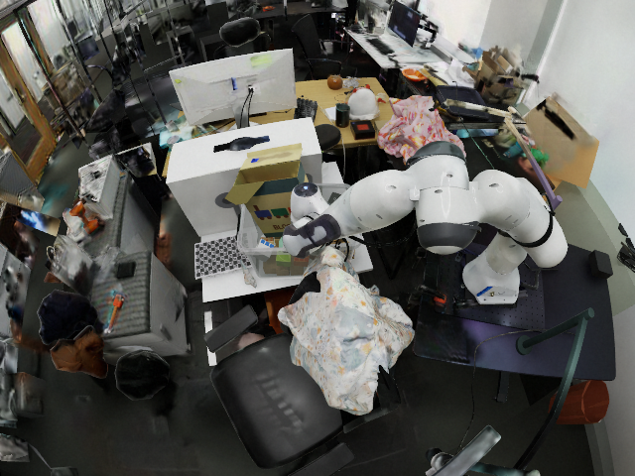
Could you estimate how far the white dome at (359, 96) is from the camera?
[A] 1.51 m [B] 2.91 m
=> [A] 1.51 m
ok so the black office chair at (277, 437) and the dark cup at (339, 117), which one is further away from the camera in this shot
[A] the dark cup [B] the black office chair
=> [A] the dark cup
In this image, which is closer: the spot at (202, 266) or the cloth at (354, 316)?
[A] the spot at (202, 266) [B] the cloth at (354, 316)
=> [B] the cloth at (354, 316)
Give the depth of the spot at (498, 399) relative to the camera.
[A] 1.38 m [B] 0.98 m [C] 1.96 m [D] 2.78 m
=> [A] 1.38 m
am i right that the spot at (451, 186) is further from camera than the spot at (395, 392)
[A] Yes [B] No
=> [B] No
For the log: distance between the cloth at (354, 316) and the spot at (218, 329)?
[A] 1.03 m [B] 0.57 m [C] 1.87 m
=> [B] 0.57 m
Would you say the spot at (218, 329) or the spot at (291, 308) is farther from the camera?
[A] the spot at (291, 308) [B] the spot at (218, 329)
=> [B] the spot at (218, 329)
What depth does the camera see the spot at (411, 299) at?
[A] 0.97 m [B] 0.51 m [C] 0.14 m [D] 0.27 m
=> [A] 0.97 m
